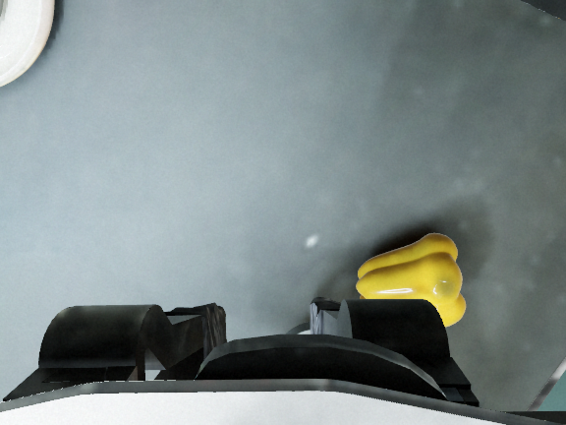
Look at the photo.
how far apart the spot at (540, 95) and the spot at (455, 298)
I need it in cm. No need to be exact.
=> 11 centimeters
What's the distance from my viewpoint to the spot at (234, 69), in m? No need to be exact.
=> 0.26 meters
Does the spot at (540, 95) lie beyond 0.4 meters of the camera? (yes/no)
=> No
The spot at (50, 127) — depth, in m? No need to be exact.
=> 0.28 meters
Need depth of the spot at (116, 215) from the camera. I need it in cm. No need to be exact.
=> 30 centimeters
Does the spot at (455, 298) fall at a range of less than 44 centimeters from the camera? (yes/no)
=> Yes
